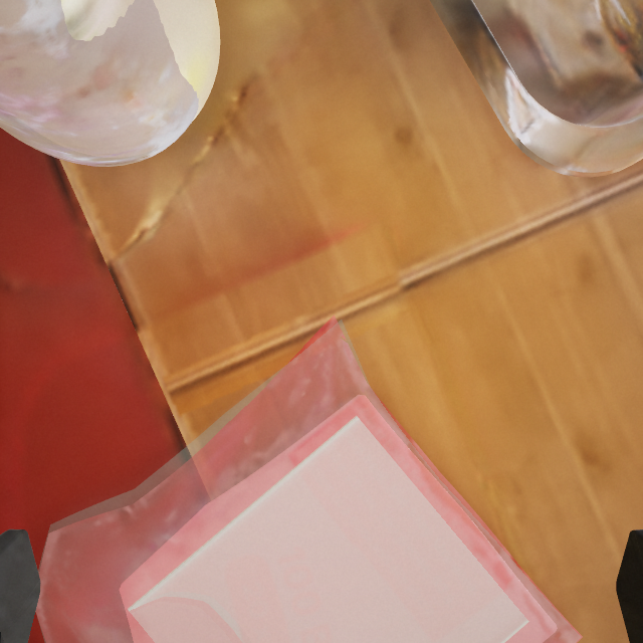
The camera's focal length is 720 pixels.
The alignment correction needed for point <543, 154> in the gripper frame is 0.078 m to the right and 0.022 m up.
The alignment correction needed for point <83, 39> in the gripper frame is 0.057 m to the left and 0.070 m up.
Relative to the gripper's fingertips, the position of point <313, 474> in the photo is higher.
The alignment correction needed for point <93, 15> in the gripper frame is 0.052 m to the left and 0.076 m up.
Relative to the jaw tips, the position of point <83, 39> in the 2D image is higher.
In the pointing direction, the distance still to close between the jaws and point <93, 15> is 0.088 m.
